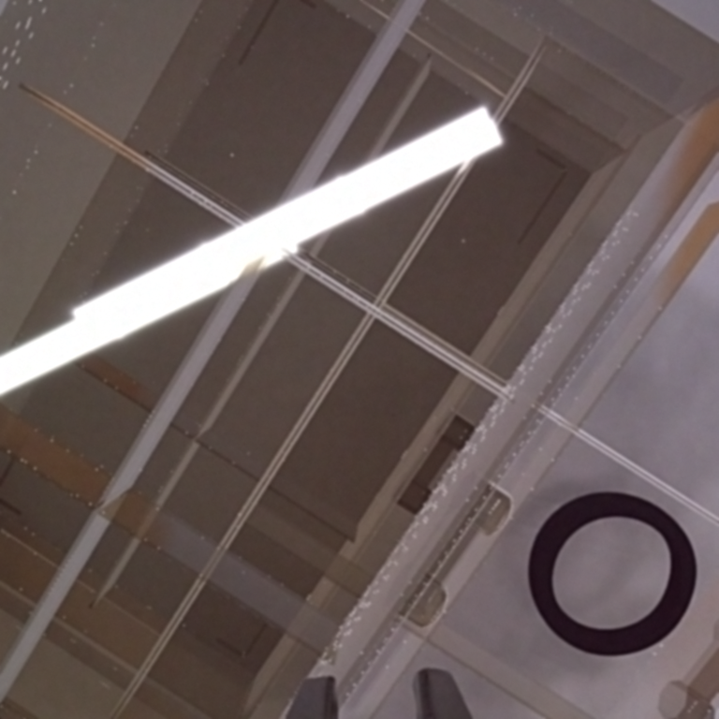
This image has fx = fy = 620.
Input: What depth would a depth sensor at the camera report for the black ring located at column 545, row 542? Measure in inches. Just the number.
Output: 6.9
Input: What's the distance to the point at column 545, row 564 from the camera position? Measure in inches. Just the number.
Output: 6.9
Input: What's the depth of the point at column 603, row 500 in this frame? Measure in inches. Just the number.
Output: 6.8
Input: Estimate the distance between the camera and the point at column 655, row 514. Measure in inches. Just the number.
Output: 6.8
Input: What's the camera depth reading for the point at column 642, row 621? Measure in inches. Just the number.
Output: 7.1
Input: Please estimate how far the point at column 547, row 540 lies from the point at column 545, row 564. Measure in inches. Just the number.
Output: 0.3
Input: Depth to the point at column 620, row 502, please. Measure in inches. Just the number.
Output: 6.8
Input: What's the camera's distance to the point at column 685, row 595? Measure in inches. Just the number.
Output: 6.8
